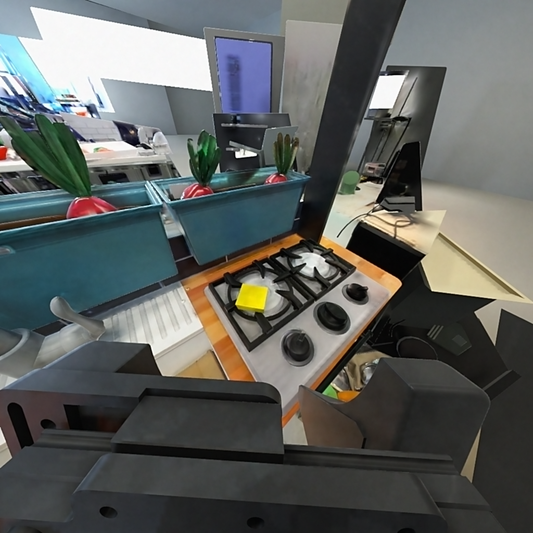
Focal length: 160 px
Query: For my lab report, what is the width of the stove knob at [293, 341]?
(A) 37 millimeters
(B) 10 millimeters
(C) 5 millimeters
(D) 19 millimeters
Result: (A)
Query: From this photo, how wide is the yellow block at [256, 296]?
(A) 286 millimeters
(B) 79 millimeters
(C) 41 millimeters
(D) 150 millimeters
Result: (C)
Query: Which is nearer to us in this shot, the red radish at [67, 161] or the teal planter box at [255, 217]?
(A) the teal planter box
(B) the red radish
Result: (B)
Query: How far off is the yellow block at [256, 296] from whoever took this picture?
(A) 79 millimeters
(B) 135 millimeters
(C) 392 millimeters
(D) 230 millimeters
Result: (D)
